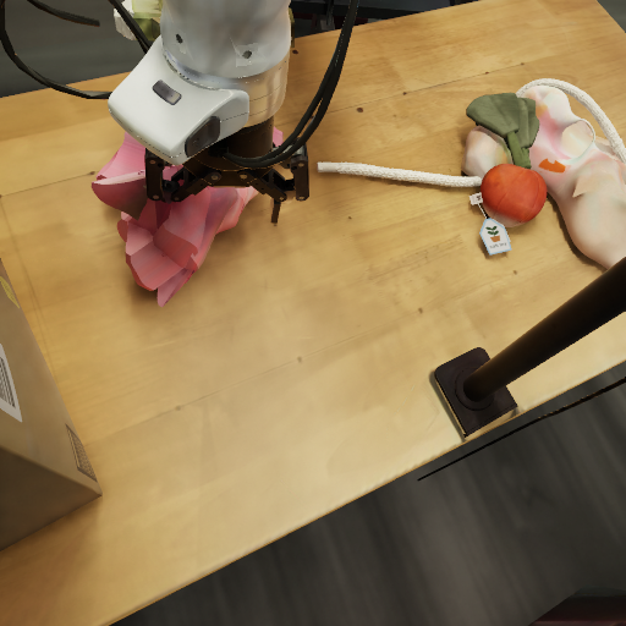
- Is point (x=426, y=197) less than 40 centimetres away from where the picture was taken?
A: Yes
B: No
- B: No
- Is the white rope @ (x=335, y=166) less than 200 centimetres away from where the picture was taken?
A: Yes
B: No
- A: Yes
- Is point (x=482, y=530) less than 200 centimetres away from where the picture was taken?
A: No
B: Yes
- B: Yes
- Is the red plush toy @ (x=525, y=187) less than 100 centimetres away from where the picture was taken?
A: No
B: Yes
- B: Yes
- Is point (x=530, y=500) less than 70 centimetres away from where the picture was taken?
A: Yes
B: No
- B: No
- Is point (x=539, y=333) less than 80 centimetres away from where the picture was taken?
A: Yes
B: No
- A: Yes
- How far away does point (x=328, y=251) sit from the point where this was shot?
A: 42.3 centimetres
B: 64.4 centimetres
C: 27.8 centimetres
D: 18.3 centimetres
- B: 64.4 centimetres
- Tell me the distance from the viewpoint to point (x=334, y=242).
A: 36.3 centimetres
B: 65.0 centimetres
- B: 65.0 centimetres
